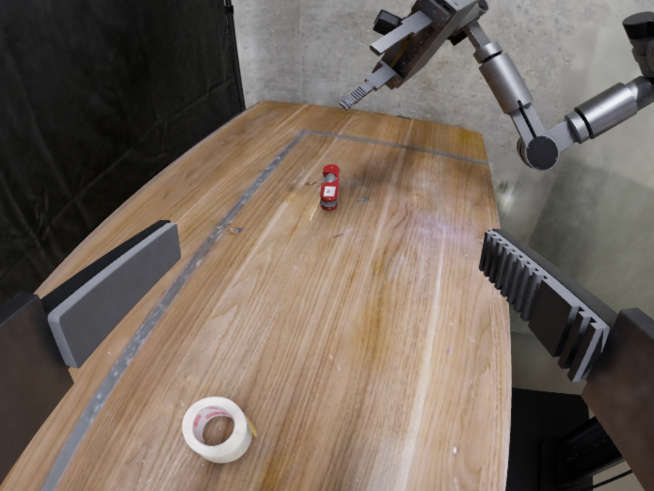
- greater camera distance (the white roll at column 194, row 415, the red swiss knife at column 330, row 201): the red swiss knife
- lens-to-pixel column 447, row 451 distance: 29 cm
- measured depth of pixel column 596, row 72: 66 cm
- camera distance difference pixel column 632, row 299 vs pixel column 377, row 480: 76 cm
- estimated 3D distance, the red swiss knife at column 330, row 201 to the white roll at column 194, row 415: 40 cm
